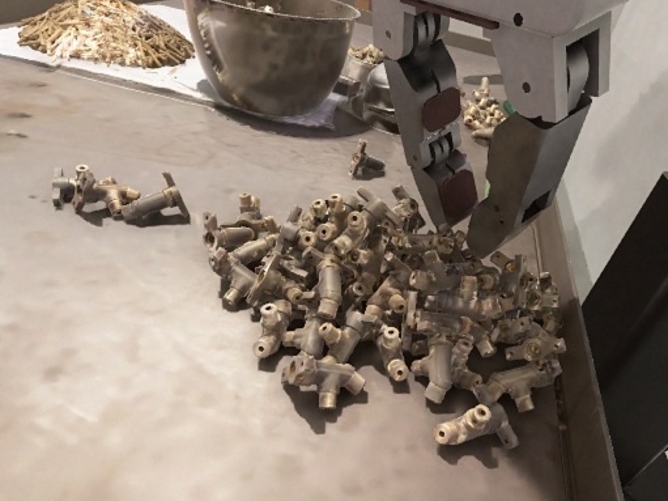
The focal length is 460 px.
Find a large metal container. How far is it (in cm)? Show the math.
Location: (296, 58)
Endpoints: (189, 29), (343, 67)
Apparent size = √((343 − 189)² + (67 − 29)²) = 159 px
Actual size ≈ 17.1 cm
Distance = focal length × actual size / apparent size = 460 × 17.1 / 159 = 49.5 cm
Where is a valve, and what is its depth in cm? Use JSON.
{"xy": [269, 280], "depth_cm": 27.8}
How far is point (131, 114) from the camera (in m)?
0.487
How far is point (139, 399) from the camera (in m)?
0.229
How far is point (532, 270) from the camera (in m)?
0.392
